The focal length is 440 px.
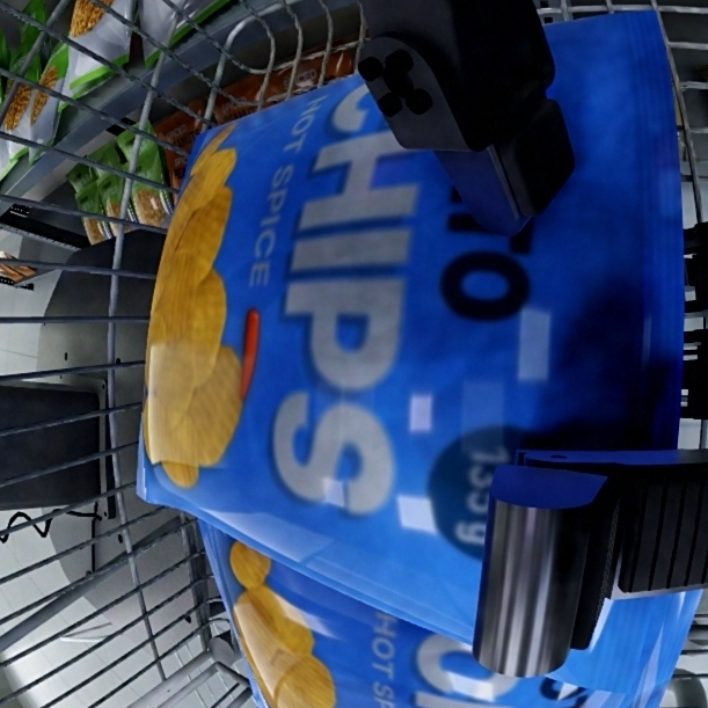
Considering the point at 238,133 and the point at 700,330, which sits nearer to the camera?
the point at 700,330

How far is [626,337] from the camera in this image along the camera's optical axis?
0.270 ft

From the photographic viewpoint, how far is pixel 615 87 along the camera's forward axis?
0.090 meters

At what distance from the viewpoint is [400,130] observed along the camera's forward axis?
0.071 meters

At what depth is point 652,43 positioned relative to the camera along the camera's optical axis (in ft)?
0.290

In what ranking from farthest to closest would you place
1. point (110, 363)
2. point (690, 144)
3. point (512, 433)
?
point (110, 363)
point (690, 144)
point (512, 433)

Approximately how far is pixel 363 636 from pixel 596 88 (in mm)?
196

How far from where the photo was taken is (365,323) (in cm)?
9.6

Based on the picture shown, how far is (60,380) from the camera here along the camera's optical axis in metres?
0.570

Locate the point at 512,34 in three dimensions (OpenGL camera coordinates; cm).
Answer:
(2.5, 5.5, -5.7)

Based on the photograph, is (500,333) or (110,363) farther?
(110,363)

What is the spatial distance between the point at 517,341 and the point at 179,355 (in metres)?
0.119

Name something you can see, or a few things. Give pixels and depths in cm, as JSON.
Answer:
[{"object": "shopping cart", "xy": [219, 650], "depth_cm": 29.7}]

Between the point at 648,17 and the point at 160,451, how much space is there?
0.234 meters

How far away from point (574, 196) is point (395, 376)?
0.057 m

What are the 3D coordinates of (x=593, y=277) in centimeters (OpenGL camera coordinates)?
(5.1, 1.6, -8.3)

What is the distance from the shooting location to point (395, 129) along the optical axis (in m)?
0.071

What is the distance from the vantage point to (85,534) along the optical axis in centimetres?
53.8
